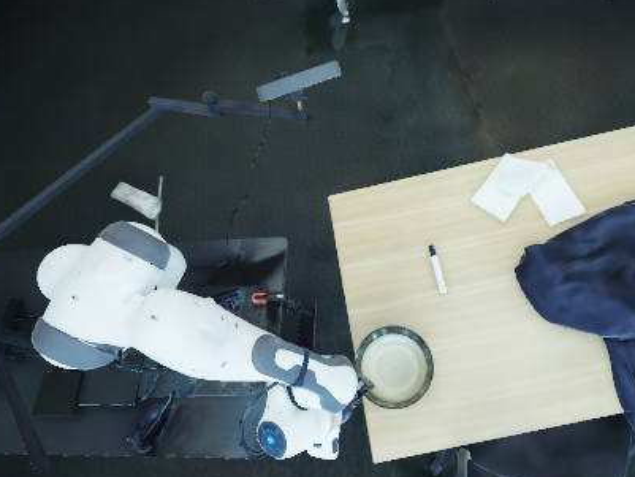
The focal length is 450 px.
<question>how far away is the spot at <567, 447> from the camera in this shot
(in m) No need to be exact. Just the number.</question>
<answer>1.2</answer>
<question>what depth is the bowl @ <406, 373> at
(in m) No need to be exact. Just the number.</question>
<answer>1.1</answer>
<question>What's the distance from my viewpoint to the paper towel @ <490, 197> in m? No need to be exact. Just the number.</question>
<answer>1.3</answer>
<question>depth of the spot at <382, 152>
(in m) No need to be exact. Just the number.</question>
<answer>2.3</answer>
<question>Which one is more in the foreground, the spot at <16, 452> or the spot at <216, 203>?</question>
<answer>spot at <16, 452></answer>
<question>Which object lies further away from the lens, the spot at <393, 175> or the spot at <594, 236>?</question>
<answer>spot at <393, 175></answer>
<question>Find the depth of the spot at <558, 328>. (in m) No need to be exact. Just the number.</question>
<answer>1.1</answer>
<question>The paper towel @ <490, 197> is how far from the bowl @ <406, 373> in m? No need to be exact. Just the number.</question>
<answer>0.6</answer>
